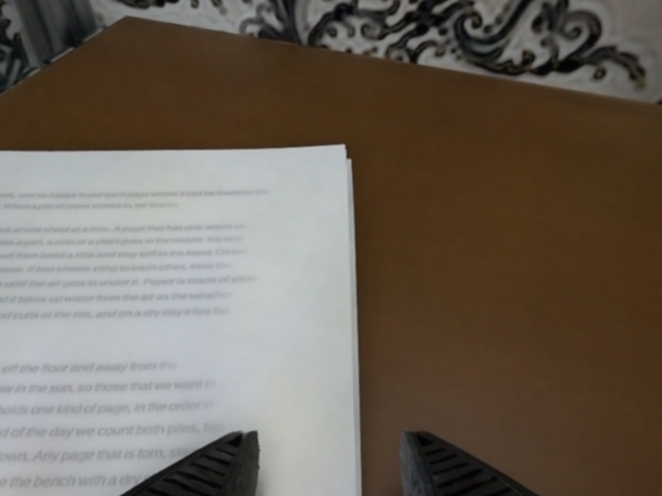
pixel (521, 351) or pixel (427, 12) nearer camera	pixel (521, 351)
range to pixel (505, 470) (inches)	5.6
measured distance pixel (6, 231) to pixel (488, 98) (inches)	8.7
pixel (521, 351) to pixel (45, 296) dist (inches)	5.8
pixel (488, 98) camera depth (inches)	10.8
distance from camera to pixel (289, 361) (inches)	6.1
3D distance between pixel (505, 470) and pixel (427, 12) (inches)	9.1
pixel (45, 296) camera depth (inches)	6.8
